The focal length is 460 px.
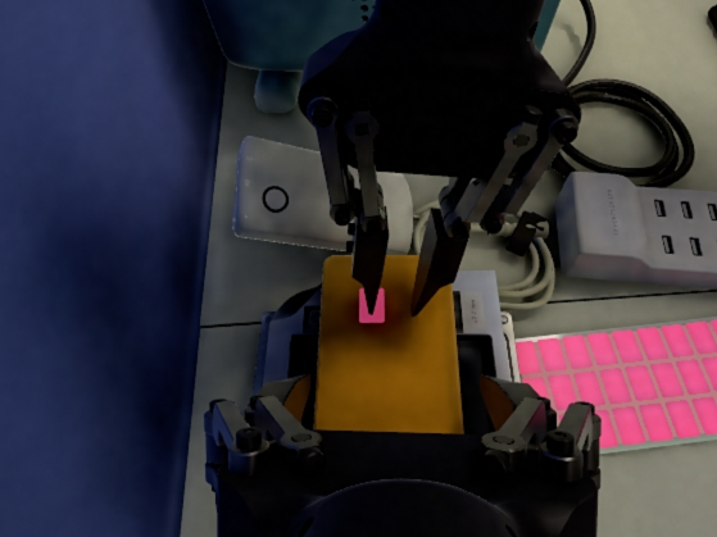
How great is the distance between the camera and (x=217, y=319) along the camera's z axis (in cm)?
29.5

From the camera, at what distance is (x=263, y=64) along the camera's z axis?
1.135 ft

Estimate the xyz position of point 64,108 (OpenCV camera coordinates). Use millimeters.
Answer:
(-120, -65, 188)

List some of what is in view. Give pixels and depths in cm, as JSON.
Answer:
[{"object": "white usb charging hub", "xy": [604, 219], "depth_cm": 27.6}, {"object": "white coiled cable", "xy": [531, 230], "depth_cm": 29.3}, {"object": "black power cord", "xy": [627, 95], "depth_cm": 35.3}]

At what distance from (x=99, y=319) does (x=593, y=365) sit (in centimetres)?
25.7

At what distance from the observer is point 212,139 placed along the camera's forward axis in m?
0.378

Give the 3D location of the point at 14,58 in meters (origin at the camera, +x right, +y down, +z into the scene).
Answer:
(-0.121, -0.074, 0.162)

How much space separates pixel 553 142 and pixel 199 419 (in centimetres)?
23.3

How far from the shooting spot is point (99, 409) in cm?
20.0

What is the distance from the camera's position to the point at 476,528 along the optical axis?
0.079 meters

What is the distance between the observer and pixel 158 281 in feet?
0.864

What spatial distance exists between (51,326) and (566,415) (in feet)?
0.587

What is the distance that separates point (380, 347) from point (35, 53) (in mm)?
189

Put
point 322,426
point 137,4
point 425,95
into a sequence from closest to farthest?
point 425,95
point 322,426
point 137,4

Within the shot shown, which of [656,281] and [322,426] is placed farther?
[656,281]

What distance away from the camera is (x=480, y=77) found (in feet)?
0.460

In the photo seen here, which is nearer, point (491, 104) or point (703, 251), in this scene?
point (491, 104)

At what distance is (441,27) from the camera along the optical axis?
120mm
